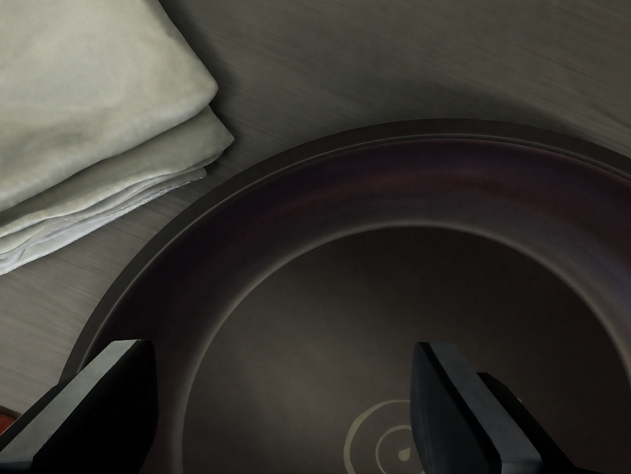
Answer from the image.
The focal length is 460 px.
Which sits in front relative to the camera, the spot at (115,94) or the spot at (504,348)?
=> spot at (115,94)
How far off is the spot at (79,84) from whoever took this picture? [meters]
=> 0.178
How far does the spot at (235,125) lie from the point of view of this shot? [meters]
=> 0.222
